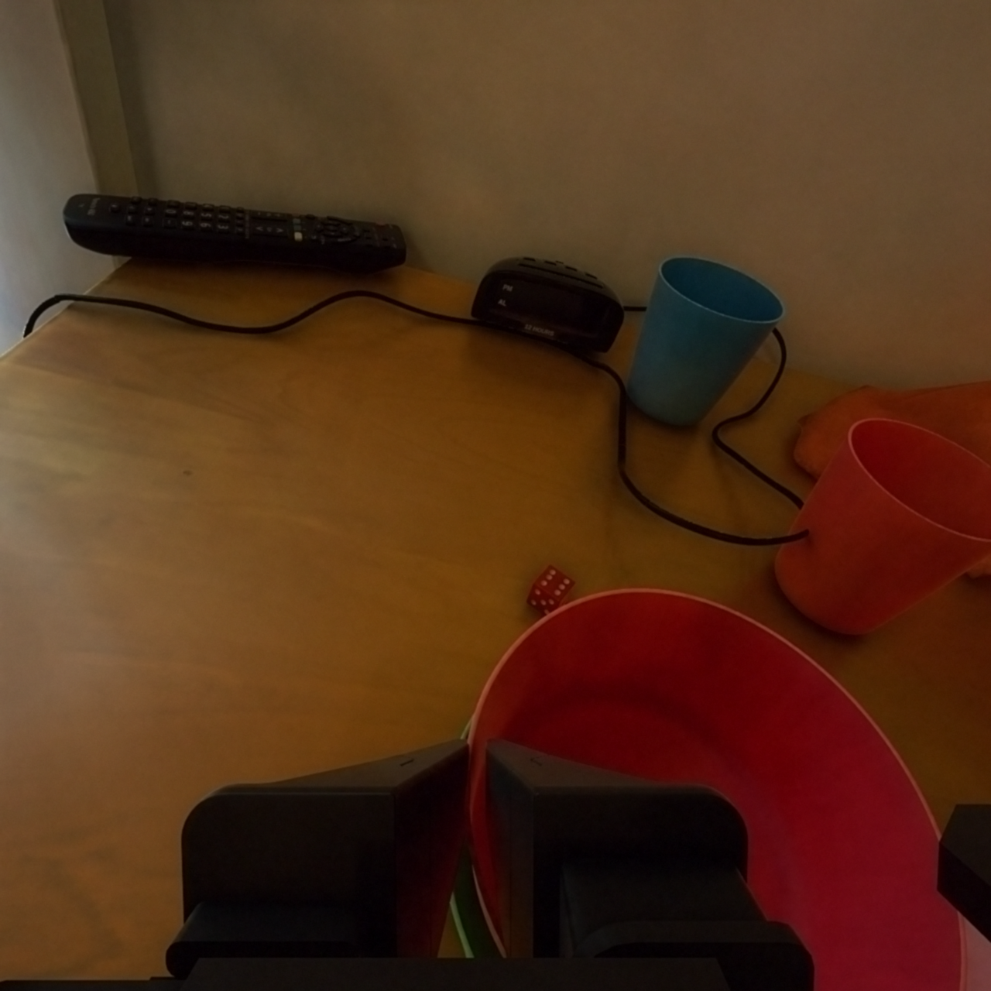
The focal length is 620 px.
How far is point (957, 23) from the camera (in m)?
0.361
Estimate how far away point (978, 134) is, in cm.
39.7
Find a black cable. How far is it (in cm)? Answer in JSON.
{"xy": [797, 537], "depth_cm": 28.3}
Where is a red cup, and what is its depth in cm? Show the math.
Position in the image: (912, 508)
Edges: (835, 631), (950, 440)
Span in pixels = sqrt((950 - 835)^2 + (631 - 440)^2) = 223 px
Physical span: about 10.4 cm
Depth = focal length * physical span / span in pixels = 620 * 10.4 / 223 = 28.9 cm
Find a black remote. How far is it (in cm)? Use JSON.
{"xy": [272, 237], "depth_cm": 41.2}
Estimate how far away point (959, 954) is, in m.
0.135
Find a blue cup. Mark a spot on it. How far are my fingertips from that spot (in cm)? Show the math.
Where the fingertips would meet: pixel (481, 754), depth: about 15.4 cm
Blue cup: pixel (684, 378), depth: about 36.6 cm
Ahead = object depth - fingertip depth = 36.6 - 15.4 = 21.2 cm
Right of the fingertips: about 11.5 cm
Down from the fingertips: about -13.4 cm
Distance = sqrt(ahead^2 + right^2 + down^2) = sqrt(21.2^2 + 11.5^2 + (-13.4)^2) = 27.6 cm
